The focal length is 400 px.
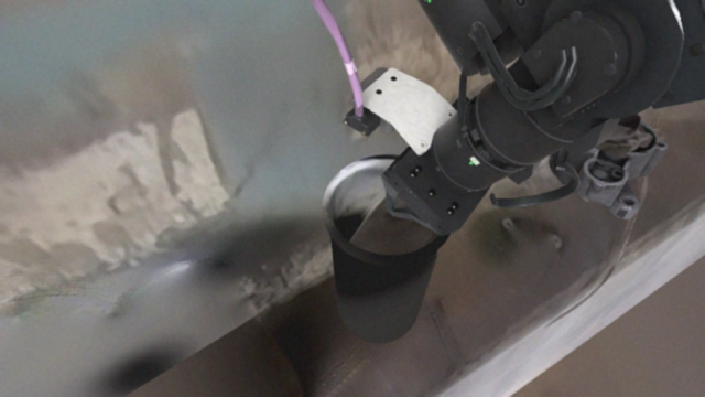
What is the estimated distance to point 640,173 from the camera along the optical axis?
0.54m

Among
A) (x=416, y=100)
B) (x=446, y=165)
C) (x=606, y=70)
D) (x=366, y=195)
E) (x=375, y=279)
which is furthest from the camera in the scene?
(x=366, y=195)

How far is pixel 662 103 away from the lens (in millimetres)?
144

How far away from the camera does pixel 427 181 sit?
0.29 m

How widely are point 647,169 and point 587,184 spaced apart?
0.11 meters

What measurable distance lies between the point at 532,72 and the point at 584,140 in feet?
0.22

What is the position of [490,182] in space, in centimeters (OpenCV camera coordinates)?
(9.5, -1.1, 27.6)

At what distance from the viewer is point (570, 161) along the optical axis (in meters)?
0.55

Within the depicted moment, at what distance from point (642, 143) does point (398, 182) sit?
397 millimetres

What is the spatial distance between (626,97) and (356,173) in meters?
0.25

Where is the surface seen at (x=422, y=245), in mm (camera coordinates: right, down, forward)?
(76, 51, 438)

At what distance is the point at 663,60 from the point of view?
137mm

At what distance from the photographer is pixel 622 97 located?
0.507 feet

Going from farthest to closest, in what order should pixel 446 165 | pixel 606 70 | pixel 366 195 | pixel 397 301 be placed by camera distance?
pixel 366 195 > pixel 397 301 > pixel 446 165 > pixel 606 70

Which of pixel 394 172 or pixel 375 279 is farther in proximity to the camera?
pixel 375 279

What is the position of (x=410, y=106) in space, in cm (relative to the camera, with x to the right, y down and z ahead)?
(4.4, -7.0, 30.4)

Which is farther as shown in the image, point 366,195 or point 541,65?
point 366,195

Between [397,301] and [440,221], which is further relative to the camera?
[397,301]

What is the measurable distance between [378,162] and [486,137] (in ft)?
0.49

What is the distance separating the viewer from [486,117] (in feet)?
0.78

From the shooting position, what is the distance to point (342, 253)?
0.34 m

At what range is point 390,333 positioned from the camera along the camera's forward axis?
0.44 meters

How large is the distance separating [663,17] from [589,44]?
0.02 meters
